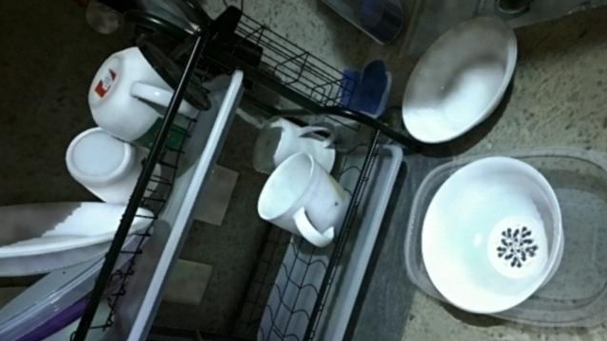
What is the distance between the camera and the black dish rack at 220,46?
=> 47.8 cm
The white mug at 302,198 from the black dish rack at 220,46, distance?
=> 21.2 cm
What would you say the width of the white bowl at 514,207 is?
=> 14.6 cm
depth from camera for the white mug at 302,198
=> 48.6 cm
